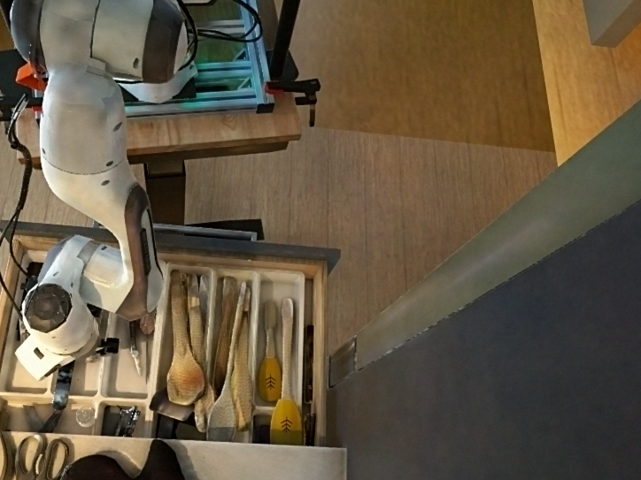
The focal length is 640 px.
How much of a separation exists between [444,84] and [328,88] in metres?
0.479

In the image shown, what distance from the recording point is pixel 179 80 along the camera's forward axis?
51.86 inches

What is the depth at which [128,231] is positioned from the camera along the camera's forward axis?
2.855 ft

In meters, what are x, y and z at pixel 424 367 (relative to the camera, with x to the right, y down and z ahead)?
(0.123, 0.151, 0.786)

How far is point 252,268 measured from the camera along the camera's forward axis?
1321mm

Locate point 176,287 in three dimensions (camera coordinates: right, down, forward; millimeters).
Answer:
(-293, 97, 1293)

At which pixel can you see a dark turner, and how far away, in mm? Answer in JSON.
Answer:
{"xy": [166, 407], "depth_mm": 1169}

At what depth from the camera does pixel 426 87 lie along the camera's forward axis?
2.552 metres

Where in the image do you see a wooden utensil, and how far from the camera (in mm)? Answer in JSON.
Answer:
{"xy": [243, 404], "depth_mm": 1216}

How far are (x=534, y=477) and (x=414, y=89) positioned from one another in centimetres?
216.9

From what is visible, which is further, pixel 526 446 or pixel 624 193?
pixel 526 446

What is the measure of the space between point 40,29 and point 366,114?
71.29 inches

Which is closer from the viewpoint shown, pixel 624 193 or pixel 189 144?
pixel 624 193

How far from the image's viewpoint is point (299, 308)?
1312 mm

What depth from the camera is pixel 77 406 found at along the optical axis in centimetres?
120.3

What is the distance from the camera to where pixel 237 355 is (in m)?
1.260

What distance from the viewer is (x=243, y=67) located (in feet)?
4.657

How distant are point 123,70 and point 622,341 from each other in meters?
0.621

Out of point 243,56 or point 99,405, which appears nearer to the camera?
point 99,405
